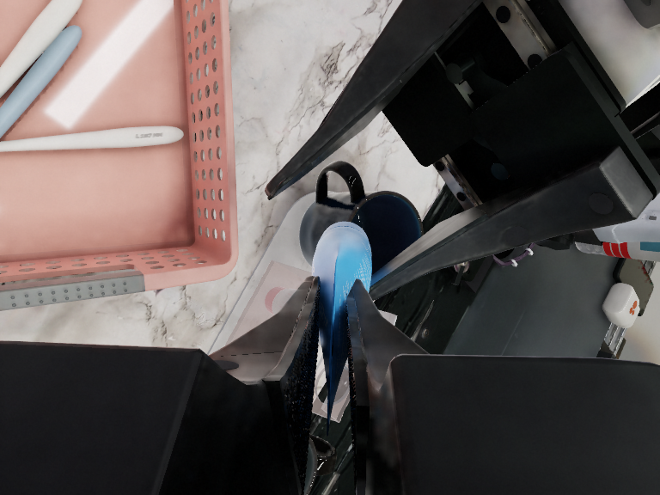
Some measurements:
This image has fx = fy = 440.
Please report the distance between the lens and the white toothbrush at pixel (38,38). Give it in cm. No need to be exact. Return JSON.
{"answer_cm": 29}

In this picture, how far from the camera is the spot at pixel (12,244) in cm? No need to be exact. Return JSON.
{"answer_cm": 31}

Estimate depth: the light blue toothbrush at pixel (54,57). Give it in cm. No need to be exact. Return JSON.
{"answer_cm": 30}

Ranking the spot at pixel (45,479) and the blue toothpaste tube at pixel (347,257) by distance from the camera, which comes out farther? Return JSON.
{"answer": "blue toothpaste tube at pixel (347,257)"}

From where the camera is, is the spot at pixel (656,107) the more distant one compared to the spot at pixel (386,351)? Return JSON.
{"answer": true}

